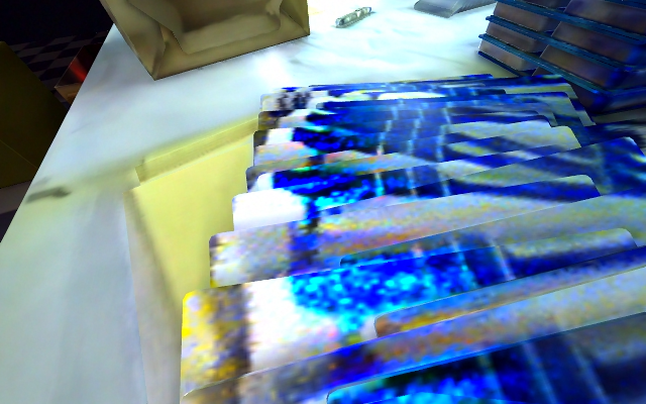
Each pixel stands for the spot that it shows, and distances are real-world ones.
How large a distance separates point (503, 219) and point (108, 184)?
22.4 centimetres

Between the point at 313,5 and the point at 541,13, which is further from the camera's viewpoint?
the point at 313,5

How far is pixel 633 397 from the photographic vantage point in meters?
0.066

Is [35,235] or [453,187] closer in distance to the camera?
[453,187]

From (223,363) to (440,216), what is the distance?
0.093m

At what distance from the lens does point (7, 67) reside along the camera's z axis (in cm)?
123.0

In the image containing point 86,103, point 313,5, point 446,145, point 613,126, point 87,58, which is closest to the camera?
point 446,145

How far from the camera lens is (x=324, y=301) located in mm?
77

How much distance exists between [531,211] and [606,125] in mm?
110

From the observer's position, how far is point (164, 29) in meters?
0.233

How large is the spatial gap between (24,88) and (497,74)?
7.148ft

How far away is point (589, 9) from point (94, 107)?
422 mm

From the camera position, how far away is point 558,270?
80 millimetres

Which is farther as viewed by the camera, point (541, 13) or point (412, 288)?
point (541, 13)

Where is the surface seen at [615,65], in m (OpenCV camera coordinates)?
(0.205, -0.096, 0.162)

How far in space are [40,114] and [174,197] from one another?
6.572ft

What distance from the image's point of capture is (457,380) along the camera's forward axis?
65mm

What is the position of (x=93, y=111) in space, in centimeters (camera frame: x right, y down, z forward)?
(-21.5, -8.5, 21.6)

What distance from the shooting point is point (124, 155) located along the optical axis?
173 millimetres

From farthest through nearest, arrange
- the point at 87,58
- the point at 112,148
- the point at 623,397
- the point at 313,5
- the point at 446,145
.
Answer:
the point at 87,58, the point at 313,5, the point at 112,148, the point at 446,145, the point at 623,397

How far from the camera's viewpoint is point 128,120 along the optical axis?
20.4 cm

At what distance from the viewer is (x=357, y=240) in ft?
0.295

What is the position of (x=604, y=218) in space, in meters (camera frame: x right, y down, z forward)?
(0.114, 0.007, 0.093)
